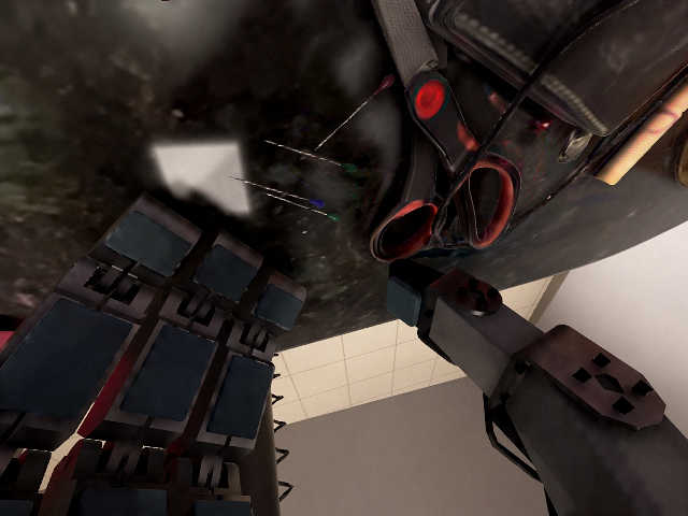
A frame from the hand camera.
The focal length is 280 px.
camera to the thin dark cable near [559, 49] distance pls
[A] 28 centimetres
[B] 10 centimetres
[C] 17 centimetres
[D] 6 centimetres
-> [B]
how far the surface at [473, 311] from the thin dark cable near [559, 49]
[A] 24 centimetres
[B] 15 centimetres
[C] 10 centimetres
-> [C]
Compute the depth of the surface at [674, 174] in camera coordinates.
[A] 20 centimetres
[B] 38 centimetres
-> [A]
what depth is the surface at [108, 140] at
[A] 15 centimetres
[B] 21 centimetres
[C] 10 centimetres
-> [C]
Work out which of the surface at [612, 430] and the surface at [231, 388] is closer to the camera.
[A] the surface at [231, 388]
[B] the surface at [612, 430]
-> [B]
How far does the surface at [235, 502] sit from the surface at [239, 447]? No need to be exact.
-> 2 centimetres
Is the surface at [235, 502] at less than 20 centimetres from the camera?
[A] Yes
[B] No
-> [A]
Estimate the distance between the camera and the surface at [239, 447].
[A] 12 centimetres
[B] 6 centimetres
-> [A]
